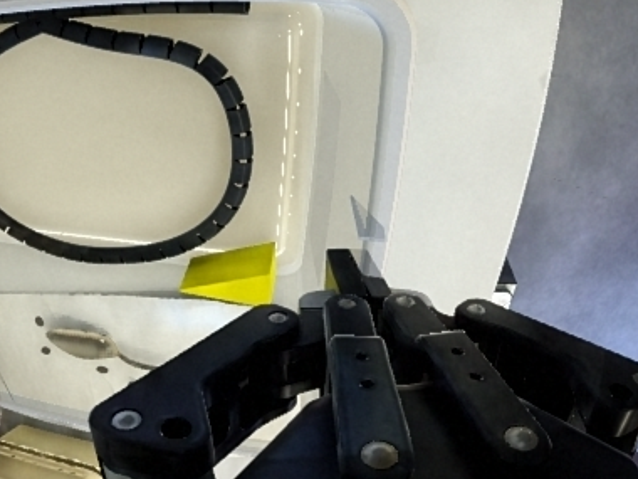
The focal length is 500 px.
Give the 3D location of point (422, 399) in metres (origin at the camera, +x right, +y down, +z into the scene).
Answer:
(0.021, 0.032, 0.095)

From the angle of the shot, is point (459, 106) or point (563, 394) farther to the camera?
point (459, 106)

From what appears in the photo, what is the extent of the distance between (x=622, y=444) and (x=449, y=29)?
0.186 metres

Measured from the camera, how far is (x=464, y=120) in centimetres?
23.7

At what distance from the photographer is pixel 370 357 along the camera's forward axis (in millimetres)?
97

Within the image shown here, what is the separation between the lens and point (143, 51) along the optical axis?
0.204 m

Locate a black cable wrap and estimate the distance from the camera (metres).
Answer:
(54, 29), 0.196 metres

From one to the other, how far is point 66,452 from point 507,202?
44.6 cm

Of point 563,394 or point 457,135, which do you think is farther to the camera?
point 457,135

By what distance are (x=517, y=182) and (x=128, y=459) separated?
23.8 centimetres

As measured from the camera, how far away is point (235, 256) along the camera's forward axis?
0.275 metres

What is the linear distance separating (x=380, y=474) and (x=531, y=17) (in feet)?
0.701

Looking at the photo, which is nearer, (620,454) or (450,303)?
(620,454)

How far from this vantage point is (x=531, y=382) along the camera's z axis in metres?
0.114

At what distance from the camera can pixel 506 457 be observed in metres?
0.072

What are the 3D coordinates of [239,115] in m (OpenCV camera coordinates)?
(-0.036, -0.058, 0.224)

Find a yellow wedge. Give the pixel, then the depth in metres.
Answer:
(257,279), 0.256 metres

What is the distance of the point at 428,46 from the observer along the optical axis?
21.7 cm

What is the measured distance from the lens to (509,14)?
20.5 centimetres
